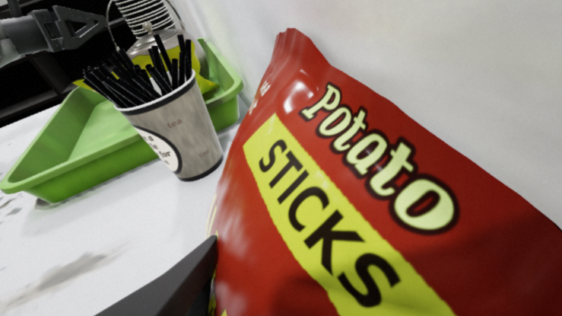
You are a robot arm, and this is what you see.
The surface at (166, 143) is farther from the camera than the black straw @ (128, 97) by 3 cm.
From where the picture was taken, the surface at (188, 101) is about 25 cm away.
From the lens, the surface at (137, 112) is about 23 cm away.
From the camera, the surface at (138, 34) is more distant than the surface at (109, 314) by 45 cm.
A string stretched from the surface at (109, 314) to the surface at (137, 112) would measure 20 cm.
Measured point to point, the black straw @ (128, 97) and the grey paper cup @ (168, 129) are 4 cm apart.
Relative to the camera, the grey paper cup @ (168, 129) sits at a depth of 25 cm.
